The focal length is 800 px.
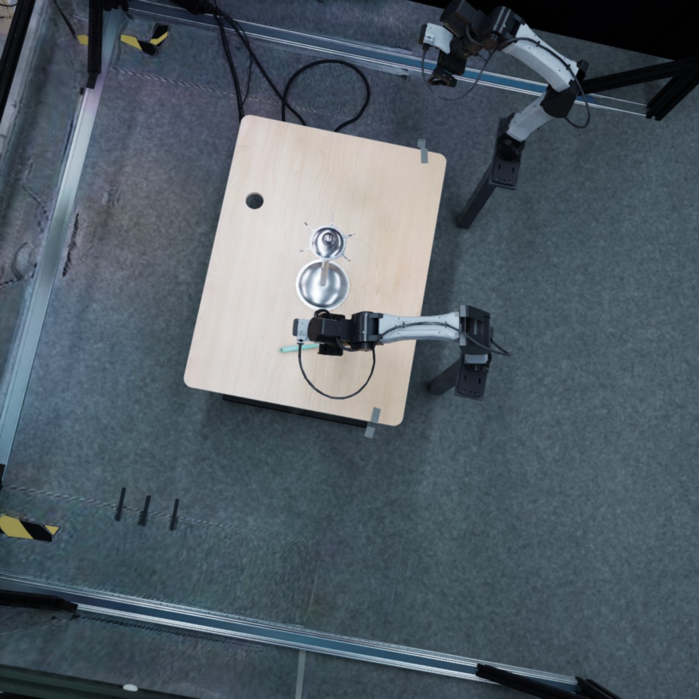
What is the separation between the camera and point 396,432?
9.091ft

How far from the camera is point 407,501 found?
8.969 feet

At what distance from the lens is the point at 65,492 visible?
2.645 meters

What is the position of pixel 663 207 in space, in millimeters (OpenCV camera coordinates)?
(1174, -529, 3000)

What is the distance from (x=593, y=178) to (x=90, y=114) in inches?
72.87

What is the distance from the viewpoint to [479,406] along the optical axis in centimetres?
281.1

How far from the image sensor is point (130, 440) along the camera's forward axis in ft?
8.829

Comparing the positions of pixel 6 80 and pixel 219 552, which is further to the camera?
pixel 219 552

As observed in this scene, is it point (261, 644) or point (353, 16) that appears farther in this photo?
point (353, 16)

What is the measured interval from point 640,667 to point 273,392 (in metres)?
1.617

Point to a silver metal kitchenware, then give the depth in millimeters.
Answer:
[328,289], 2194 millimeters

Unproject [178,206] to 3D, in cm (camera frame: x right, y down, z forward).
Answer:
(-60.4, -50.8, 284.4)

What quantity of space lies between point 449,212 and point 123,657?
1.876m

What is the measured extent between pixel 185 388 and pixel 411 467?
2.684 feet

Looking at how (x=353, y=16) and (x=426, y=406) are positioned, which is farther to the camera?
(x=353, y=16)

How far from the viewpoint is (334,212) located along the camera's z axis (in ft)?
7.394

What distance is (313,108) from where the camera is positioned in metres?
2.950

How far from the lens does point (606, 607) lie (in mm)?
2729
